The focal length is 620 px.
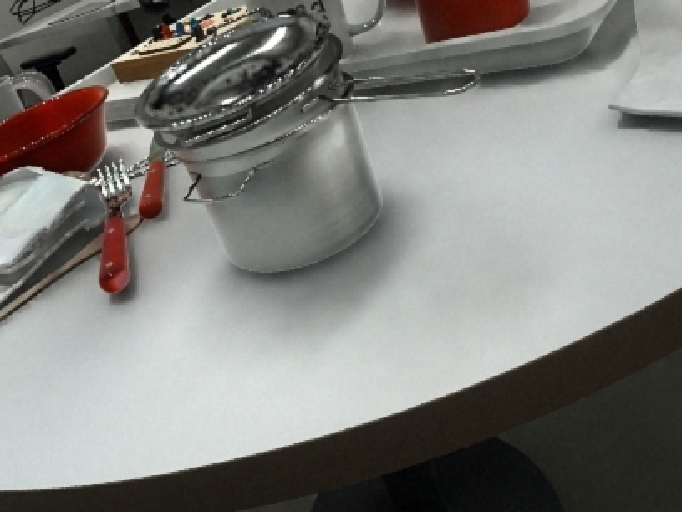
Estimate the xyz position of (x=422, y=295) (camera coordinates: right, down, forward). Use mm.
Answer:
(33, 16, 261)

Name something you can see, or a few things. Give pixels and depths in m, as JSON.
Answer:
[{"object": "round metal container", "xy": [285, 119], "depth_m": 0.264}]

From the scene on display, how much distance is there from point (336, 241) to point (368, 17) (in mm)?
431

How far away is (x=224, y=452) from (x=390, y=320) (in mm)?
84

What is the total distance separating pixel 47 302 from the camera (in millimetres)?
357

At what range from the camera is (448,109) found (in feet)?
1.351

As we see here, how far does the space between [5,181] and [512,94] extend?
0.375 meters

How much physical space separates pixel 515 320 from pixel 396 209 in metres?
0.108

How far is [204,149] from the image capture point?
0.880 feet

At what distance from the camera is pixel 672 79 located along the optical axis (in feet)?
1.088

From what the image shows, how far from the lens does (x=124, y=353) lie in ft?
0.944

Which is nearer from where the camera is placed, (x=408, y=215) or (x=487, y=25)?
(x=408, y=215)

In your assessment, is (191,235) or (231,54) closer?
(231,54)

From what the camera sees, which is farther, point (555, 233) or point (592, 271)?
point (555, 233)

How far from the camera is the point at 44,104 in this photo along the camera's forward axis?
1.942ft

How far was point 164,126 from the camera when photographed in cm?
25.8

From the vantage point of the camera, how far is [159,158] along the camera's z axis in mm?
498

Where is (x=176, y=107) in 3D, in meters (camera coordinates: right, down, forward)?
(-0.079, -0.071, 0.292)
